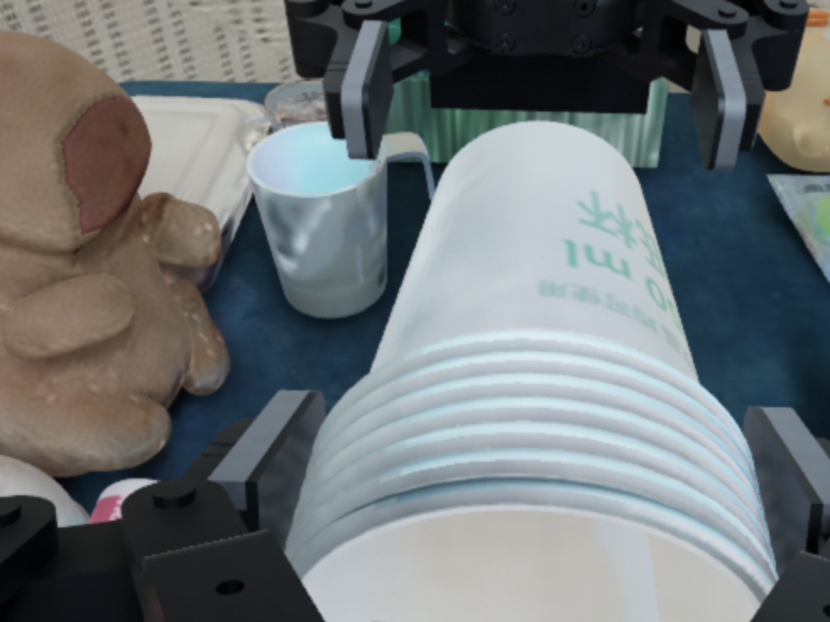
Relative to the end effector, the cup near column 308, row 244 falls on the left.
The approach depth from the fingertips to the cup near column 308, row 244 is about 35.7 centimeters.
The camera's distance to the brown capybara plush near column 2, row 340 comes out to 40.0 centimeters.
